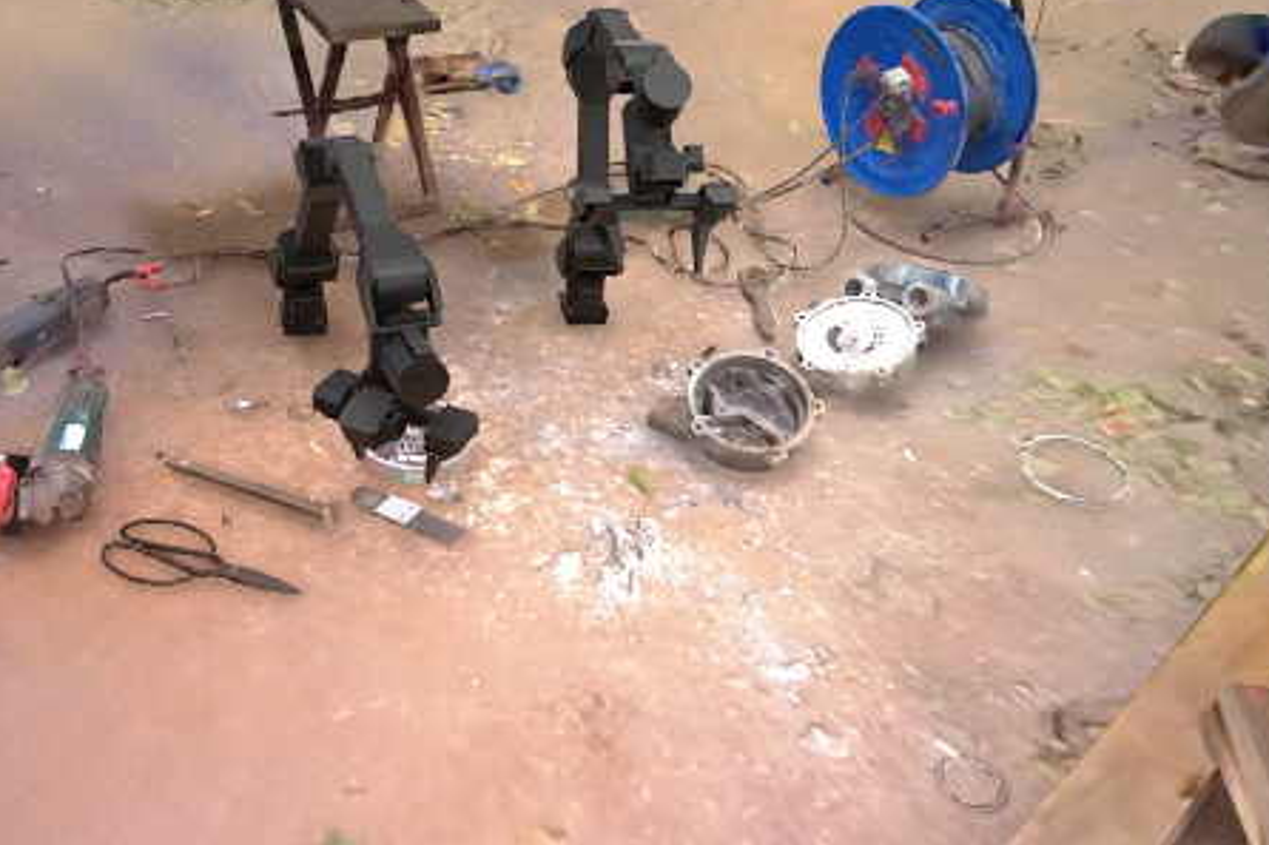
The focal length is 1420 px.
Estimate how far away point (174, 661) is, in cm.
145.9
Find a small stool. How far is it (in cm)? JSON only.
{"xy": [325, 9], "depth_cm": 206.4}
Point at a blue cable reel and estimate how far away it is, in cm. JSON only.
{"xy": [940, 75], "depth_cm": 218.4}
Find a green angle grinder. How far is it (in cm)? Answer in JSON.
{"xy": [75, 439], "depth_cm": 164.1}
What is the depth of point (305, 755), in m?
1.376
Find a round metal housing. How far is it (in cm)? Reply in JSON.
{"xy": [763, 396], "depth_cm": 187.5}
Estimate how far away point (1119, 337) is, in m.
2.152
